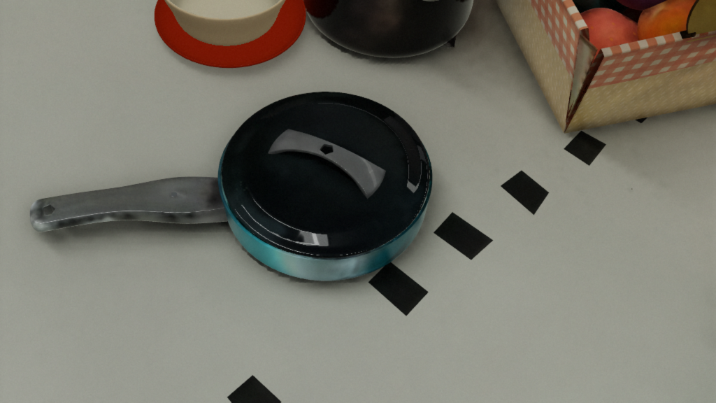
Input: dist the teal frying pan located at (144, 197) to the frying pan lid located at (274, 181)? (Unit: cm)
Output: Approx. 6.9 centimetres.
Input: In this picture, how far from the camera is the frying pan lid located at (274, 181)? (Unit: cm)
Output: Approx. 52.3 centimetres.
Input: how far away is the teal frying pan located at (144, 197) from the camera in this shot
(Unit: cm)
Output: Approx. 52.7 centimetres.
Input: From where this photo was taken, how far away is the point at (317, 213)? (Unit: cm)
Output: Approx. 51.2 centimetres.
